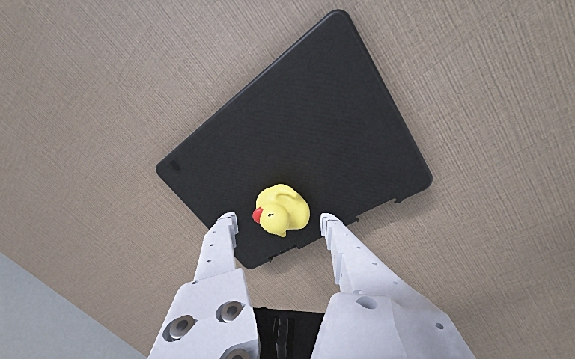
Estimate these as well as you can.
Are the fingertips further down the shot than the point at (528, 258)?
No.
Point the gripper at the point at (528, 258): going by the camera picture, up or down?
Down.
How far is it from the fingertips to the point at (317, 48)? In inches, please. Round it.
4 in.
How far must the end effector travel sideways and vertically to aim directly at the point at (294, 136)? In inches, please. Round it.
Left by 0 in and up by 2 in.
